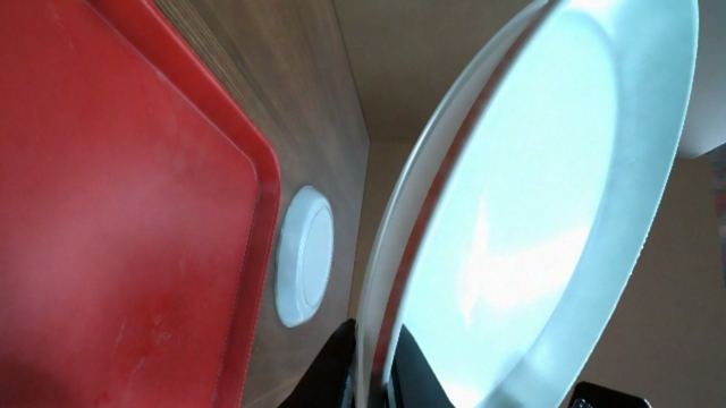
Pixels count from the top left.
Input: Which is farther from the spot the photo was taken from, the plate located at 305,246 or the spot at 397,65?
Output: The more distant is the spot at 397,65.
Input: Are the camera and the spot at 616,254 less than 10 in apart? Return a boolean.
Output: true
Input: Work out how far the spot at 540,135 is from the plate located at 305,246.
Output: That's roughly 13.1 in.
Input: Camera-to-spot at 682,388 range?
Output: It's 29.4 in away.
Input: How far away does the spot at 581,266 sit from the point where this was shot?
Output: It's about 7.6 in away.
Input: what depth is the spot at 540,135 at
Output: Maybe 4.5 in.
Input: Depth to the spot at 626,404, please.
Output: Close to 8.4 in.
